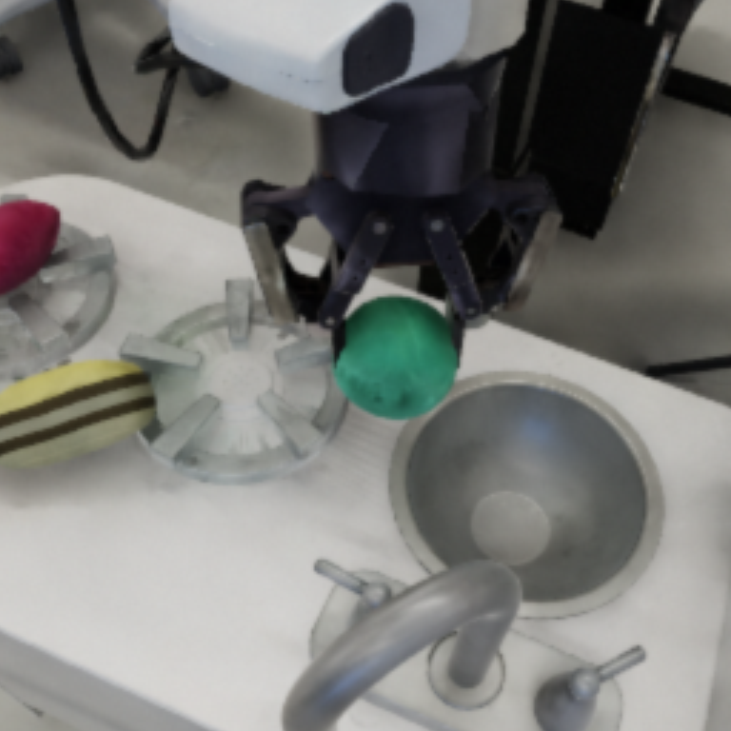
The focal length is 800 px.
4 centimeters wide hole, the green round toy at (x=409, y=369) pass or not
Nope

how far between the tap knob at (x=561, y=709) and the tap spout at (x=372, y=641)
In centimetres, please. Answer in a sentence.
The segment joining the tap knob at (x=561, y=709) and the tap spout at (x=372, y=641) has a length of 14.9 centimeters.

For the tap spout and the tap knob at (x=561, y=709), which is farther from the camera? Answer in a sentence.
Checking the tap spout against the tap knob at (x=561, y=709), the farther from the camera turns out to be the tap knob.

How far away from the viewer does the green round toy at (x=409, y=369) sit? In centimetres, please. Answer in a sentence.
The camera depth at the green round toy at (x=409, y=369) is 39.2 centimeters.

